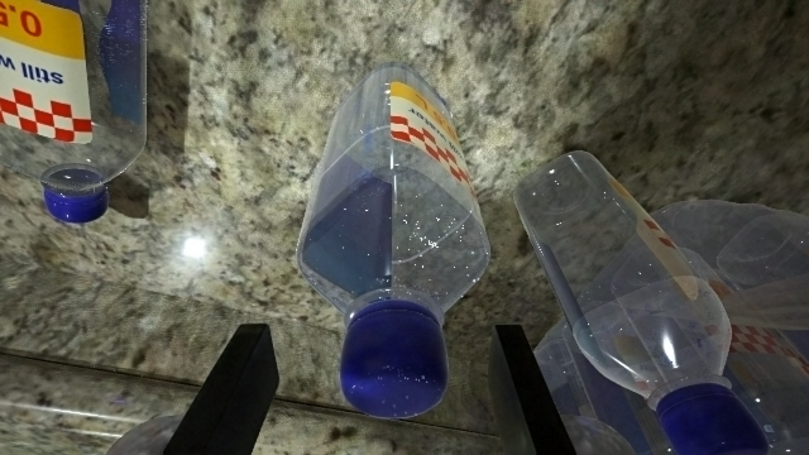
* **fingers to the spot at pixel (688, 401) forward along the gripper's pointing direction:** 2.1 cm.
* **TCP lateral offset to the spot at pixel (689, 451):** Right by 11.1 cm.
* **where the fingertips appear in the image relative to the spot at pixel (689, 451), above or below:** Above.
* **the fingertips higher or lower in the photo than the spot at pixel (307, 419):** Higher.
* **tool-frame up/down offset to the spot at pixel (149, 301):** Down by 12.1 cm.
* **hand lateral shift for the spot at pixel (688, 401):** Right by 11.4 cm.
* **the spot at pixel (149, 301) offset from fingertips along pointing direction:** 19.2 cm.
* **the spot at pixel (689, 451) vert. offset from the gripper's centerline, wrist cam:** Down by 5.9 cm.
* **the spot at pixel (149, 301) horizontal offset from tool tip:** Left by 21.6 cm.
